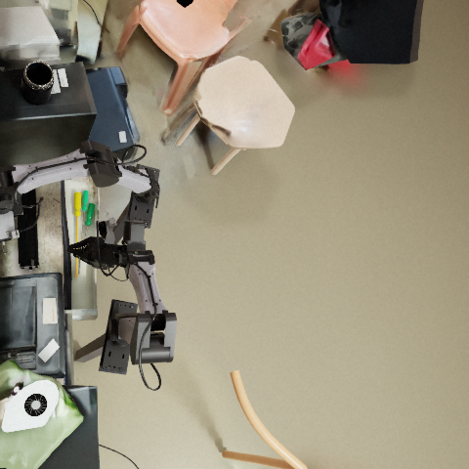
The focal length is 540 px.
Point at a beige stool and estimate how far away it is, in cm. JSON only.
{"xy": [224, 104], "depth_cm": 240.8}
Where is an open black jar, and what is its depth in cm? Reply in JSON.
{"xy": [38, 83], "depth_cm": 141.2}
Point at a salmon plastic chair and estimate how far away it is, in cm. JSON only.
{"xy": [190, 23], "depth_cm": 264.3}
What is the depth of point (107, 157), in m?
1.40
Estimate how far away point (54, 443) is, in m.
1.13
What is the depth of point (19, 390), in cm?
110.8
